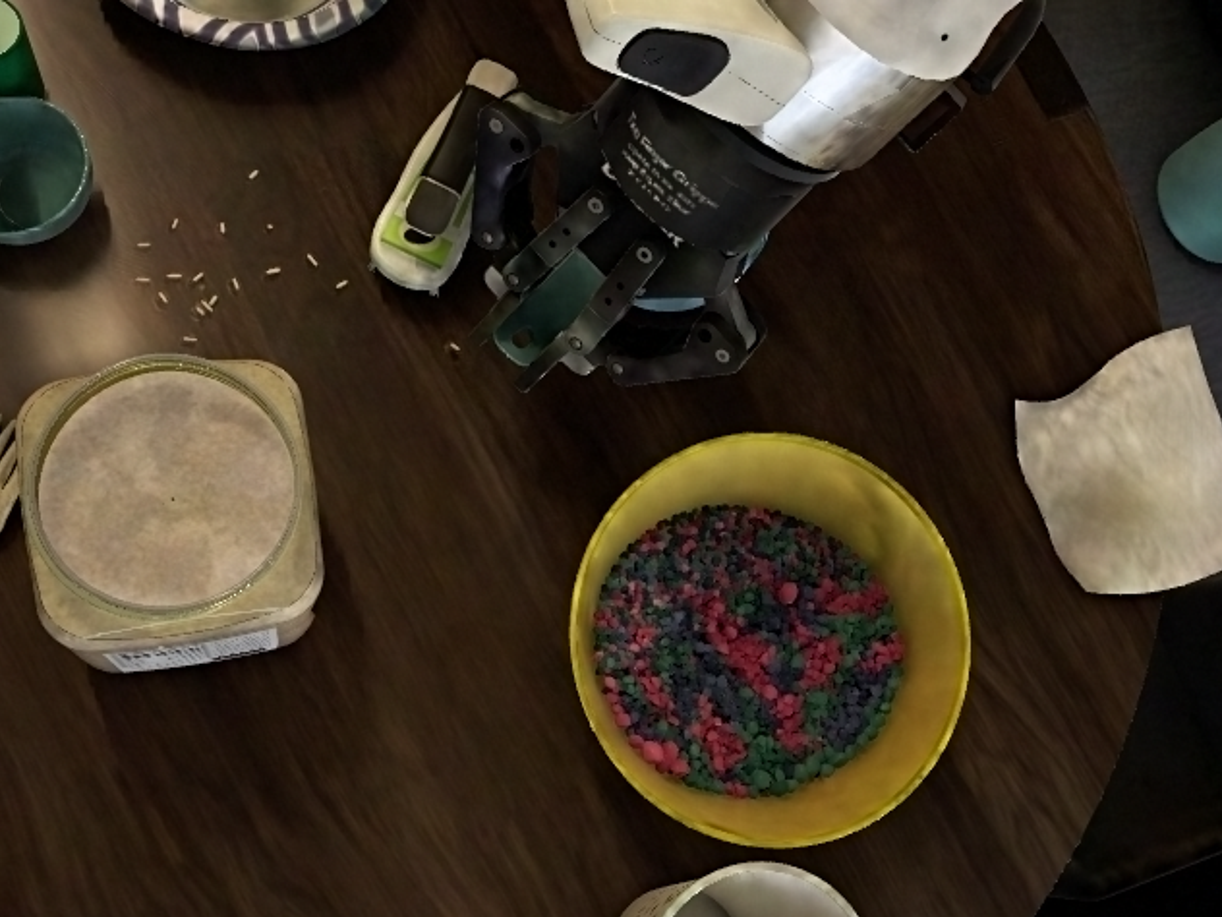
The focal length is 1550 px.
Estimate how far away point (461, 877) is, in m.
0.659
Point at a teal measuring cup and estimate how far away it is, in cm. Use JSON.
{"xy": [12, 161], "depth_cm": 67.0}
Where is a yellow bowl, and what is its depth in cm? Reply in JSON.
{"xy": [795, 461], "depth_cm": 67.7}
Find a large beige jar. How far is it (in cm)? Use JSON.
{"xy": [132, 461], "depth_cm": 54.5}
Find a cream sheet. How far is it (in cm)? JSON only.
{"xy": [1103, 443], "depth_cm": 76.7}
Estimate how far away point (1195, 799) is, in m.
1.247
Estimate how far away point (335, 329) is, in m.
0.693
